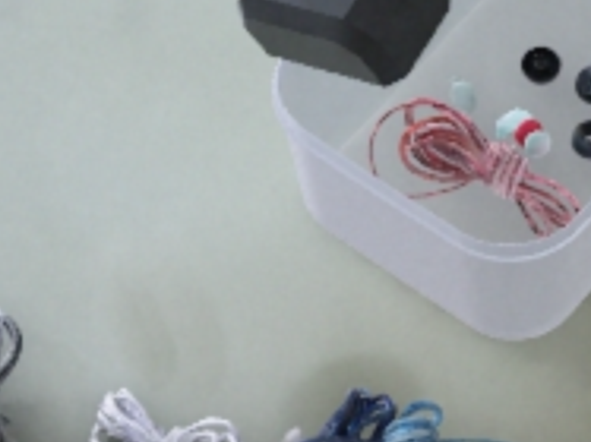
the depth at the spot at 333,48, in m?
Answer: About 1.32 m.
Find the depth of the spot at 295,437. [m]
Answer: Estimated at 1.38 m.
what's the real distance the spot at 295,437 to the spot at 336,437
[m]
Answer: They're about 0.02 m apart.
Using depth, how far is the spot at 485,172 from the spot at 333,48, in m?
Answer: approx 0.13 m
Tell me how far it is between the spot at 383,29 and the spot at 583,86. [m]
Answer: Just about 0.17 m.
